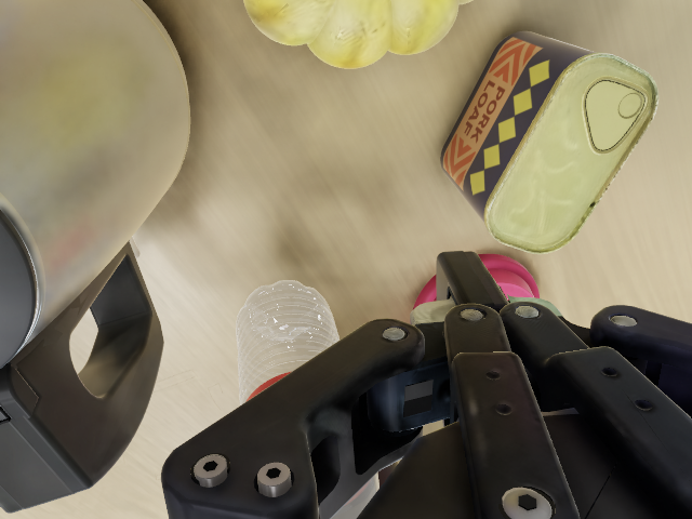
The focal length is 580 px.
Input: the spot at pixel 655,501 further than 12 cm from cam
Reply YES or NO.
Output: NO
